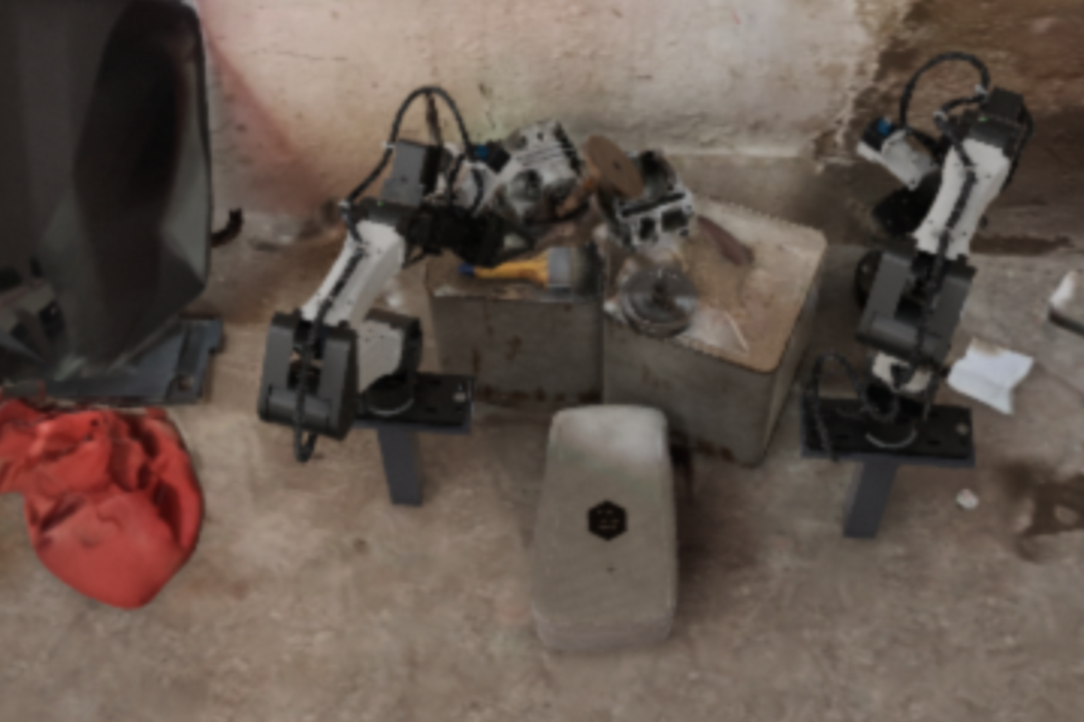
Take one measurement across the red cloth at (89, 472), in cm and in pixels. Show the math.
True size ≈ 24.2 cm
Edge pixels: (33, 549), (137, 408)
Apparent size = sqrt((137 - 33)^2 + (549 - 408)^2) = 175 px
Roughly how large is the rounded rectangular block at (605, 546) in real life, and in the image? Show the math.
True size ≈ 32.3 cm
Edge pixels: (605, 405), (605, 648)
Apparent size = 648 - 405 = 243 px
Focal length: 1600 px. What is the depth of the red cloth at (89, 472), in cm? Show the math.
Distance = focal length * true size / apparent size = 1600 * 24.2 / 175 = 221.3 cm
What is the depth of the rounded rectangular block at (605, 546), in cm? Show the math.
Distance = focal length * true size / apparent size = 1600 * 32.3 / 243 = 212.7 cm
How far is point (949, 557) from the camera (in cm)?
214.5
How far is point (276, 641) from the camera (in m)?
2.110
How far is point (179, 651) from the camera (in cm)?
210.8
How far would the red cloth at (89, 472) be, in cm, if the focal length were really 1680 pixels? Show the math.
Distance = focal length * true size / apparent size = 1680 * 24.2 / 175 = 232.3 cm
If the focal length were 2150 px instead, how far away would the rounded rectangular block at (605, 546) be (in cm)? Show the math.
Distance = focal length * true size / apparent size = 2150 * 32.3 / 243 = 285.8 cm
